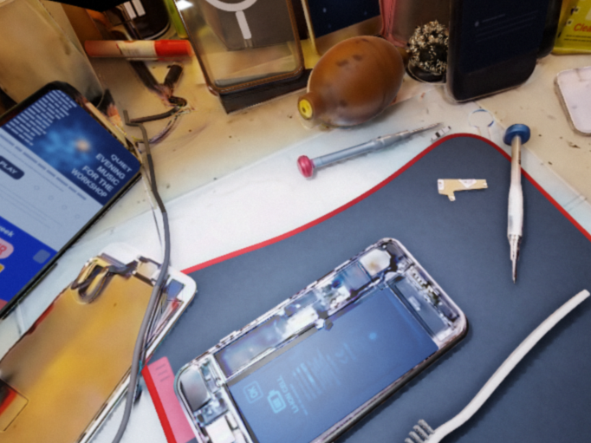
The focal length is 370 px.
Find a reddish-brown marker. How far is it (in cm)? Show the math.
Pixel: (93, 48)
Opposite edges: (85, 48), (159, 48)
Size in the image = 159 - 85 = 74 px
True size: about 6.4 cm
Depth = focal length * true size / size in the image = 370 * 6.4 / 74 = 32.0 cm
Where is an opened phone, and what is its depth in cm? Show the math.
Pixel: (273, 378)
Opposite edges: (276, 306), (357, 423)
Size in the image = sqrt((357 - 276)^2 + (423 - 306)^2) = 142 px
True size: about 7.8 cm
Depth = focal length * true size / size in the image = 370 * 7.8 / 142 = 20.3 cm
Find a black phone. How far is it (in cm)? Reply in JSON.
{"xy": [503, 0], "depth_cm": 26.0}
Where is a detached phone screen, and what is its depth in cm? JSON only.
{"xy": [39, 419], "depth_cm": 19.3}
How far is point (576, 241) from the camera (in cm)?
24.2
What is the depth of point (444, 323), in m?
0.212
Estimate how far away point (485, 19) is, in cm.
26.4
